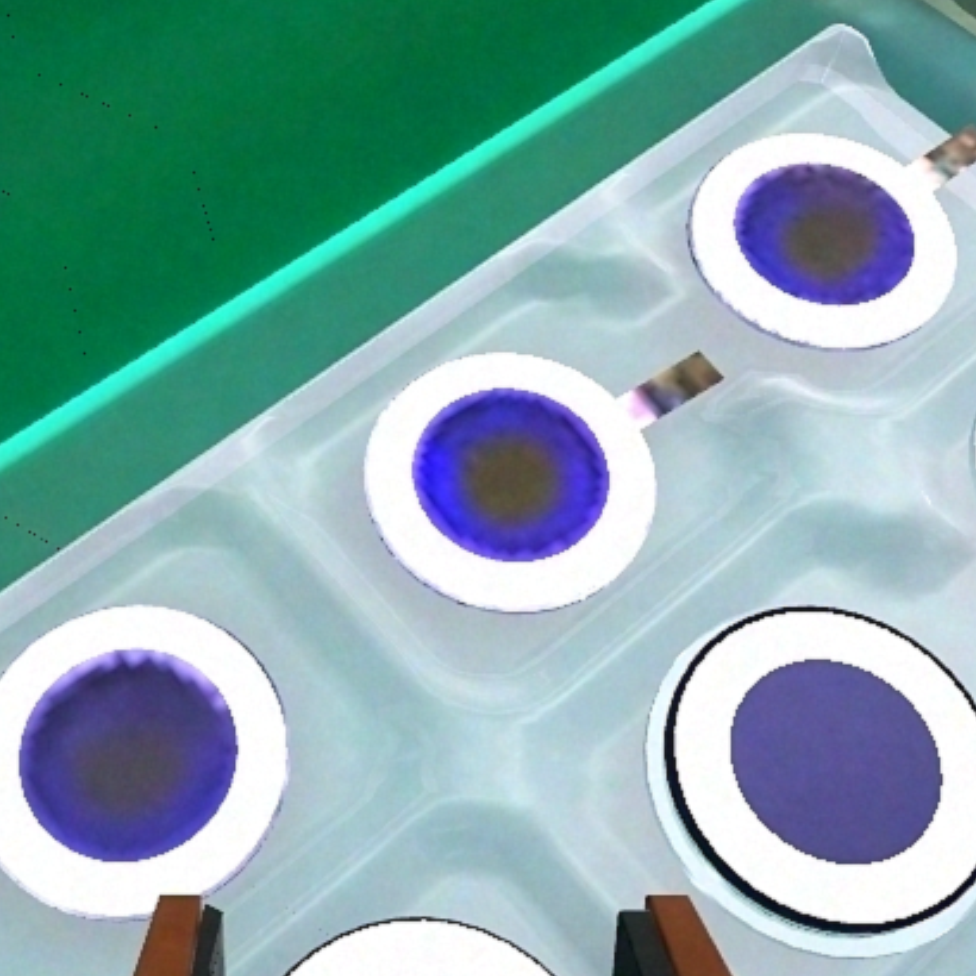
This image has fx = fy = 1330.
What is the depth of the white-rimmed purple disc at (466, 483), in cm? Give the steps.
True span ≈ 4.2 cm
Edges: (364, 485), (654, 481)
Span in the image = √((654 − 364)² + (485 − 481)²) = 290 px
Distance from the camera = focal length × true span / span in the image = 1330 × 4.2 / 290 = 19.3 cm
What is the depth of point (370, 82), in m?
0.249
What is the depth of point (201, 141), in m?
0.243
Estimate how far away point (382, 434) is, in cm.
19.7
